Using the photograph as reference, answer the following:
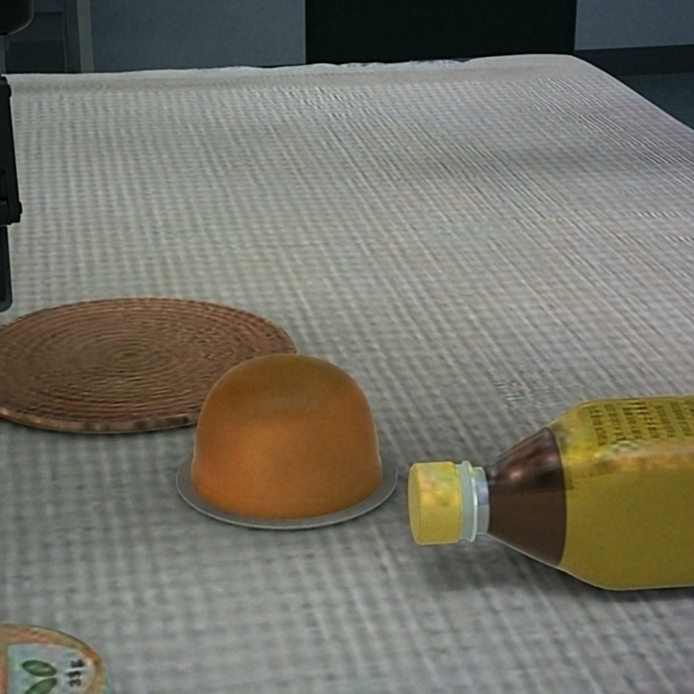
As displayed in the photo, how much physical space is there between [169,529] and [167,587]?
44mm

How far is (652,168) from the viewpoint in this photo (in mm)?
1108

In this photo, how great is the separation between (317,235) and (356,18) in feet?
4.432

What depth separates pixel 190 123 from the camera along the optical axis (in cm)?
122.1

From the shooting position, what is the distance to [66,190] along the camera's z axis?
1.060 m

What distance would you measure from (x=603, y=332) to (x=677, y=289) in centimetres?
8.0

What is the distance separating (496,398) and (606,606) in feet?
0.604

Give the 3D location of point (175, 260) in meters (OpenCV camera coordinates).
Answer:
(-0.098, -0.049, 0.933)

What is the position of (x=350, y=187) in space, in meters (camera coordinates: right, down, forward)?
(0.002, -0.104, 1.067)

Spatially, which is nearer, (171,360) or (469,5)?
(171,360)

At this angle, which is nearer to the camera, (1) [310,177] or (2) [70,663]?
(2) [70,663]

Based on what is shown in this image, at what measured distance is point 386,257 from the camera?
0.938m

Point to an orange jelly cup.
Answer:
(295,469)

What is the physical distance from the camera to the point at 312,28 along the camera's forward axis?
2270mm

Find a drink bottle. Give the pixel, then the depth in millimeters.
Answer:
[618, 499], 573 millimeters

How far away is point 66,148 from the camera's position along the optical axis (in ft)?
3.791

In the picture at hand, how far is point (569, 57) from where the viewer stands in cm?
143.1

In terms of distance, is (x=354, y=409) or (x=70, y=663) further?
(x=354, y=409)

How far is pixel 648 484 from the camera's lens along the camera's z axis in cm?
57.2
